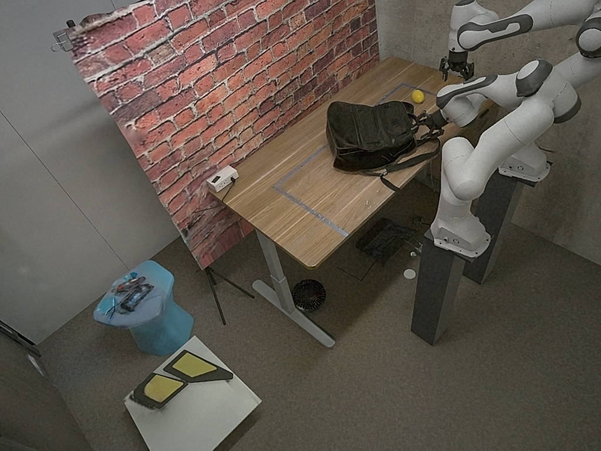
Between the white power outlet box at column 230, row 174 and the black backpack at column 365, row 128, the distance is 0.68 m.
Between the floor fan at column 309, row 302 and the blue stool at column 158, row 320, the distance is 0.85 m.
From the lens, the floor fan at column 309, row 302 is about 2.45 m away.
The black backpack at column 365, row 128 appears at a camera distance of 1.93 m.
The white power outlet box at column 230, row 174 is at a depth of 1.98 m.
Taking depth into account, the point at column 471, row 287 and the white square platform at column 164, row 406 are 1.82 m apart.
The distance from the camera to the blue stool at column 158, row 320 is 2.15 m.
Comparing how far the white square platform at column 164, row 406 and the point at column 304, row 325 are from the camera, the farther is the point at column 304, row 325.
